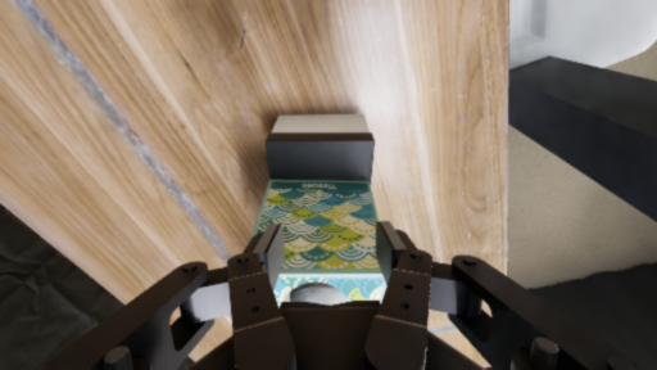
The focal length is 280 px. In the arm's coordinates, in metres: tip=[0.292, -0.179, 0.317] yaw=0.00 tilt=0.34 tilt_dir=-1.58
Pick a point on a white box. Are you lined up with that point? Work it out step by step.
White box: at (336, 122)
Where the gripper would land: (327, 107)
Gap right in the image ≈ 0.010 m
Gap up in the image ≈ -0.009 m
Image right, in the arm's axes = (cos(yaw), sin(yaw)) = (cos(0.00), sin(0.00)) = (1.000, 0.000)
Image up, in the arm's axes = (-sin(yaw), cos(yaw)) = (0.000, 1.000)
Move = gap right × image right + gap up × image up = 0.010 × (1.000, 0.000) + (-0.009) × (0.000, 1.000) = (0.010, -0.009) m
Target = tip + move = (0.292, -0.179) + (0.010, -0.009) = (0.302, -0.188) m
Distance to move = √(0.010² + (-0.009)²) = 0.013 m
Lined up (within 0.02 m)? 0.013 < 0.02, so yes
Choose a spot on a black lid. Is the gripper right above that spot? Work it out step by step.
Black lid: at (326, 159)
Where the gripper would land: (327, 107)
Gap right in the image ≈ -0.003 m
Gap up in the image ≈ -0.030 m
Image right, in the arm's axes = (cos(yaw), sin(yaw)) = (cos(0.00), sin(0.00)) = (1.000, 0.000)
Image up, in the arm's axes = (-sin(yaw), cos(yaw)) = (0.000, 1.000)
Move = gap right × image right + gap up × image up = -0.003 × (1.000, 0.000) + (-0.030) × (0.000, 1.000) = (-0.003, -0.030) m
Target = tip + move = (0.292, -0.179) + (-0.003, -0.030) = (0.289, -0.209) m
Distance to move = √((-0.003)² + (-0.030)²) = 0.030 m
Lined up (within 0.02 m)? 0.030 ≥ 0.02, so no
